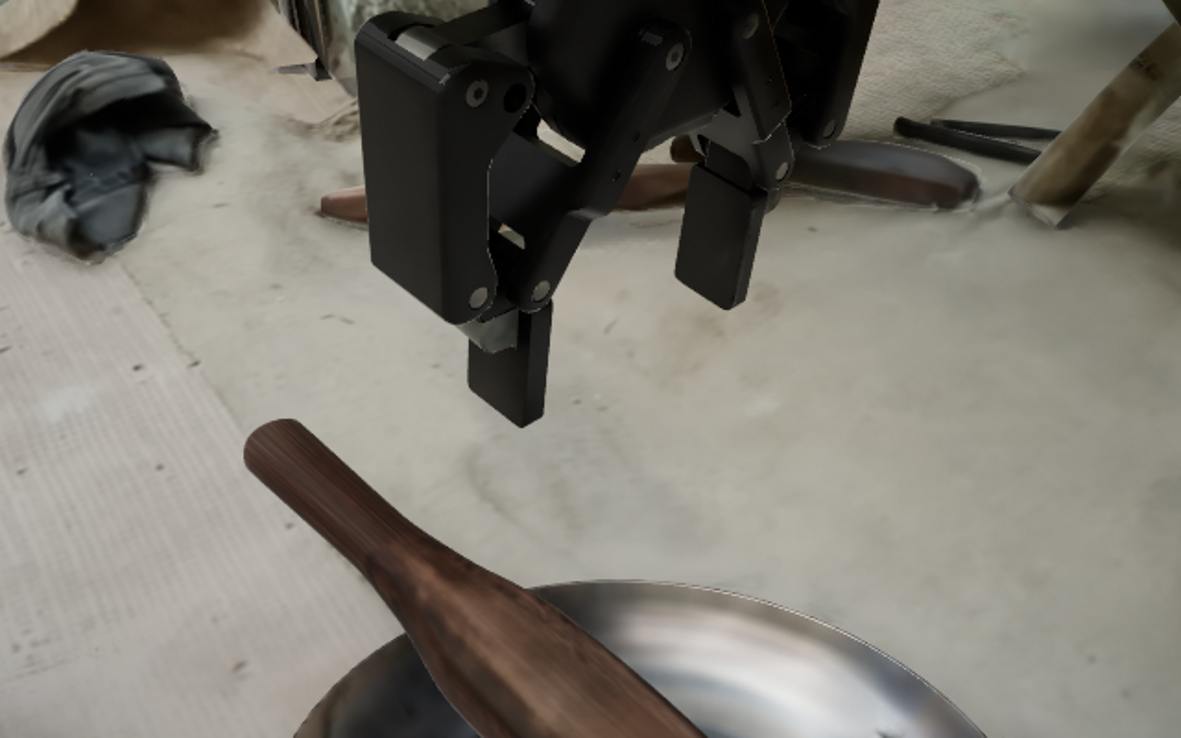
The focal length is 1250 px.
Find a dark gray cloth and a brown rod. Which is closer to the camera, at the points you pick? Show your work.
Dark gray cloth: at (120, 100), depth: about 95.1 cm
Brown rod: at (1119, 117), depth: about 80.0 cm
Compare the depths: 80.0 < 95.1
Answer: brown rod
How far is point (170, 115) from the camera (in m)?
0.981
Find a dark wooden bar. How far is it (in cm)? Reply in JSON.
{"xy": [829, 172], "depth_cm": 87.8}
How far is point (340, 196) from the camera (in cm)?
90.4
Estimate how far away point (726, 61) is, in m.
0.278
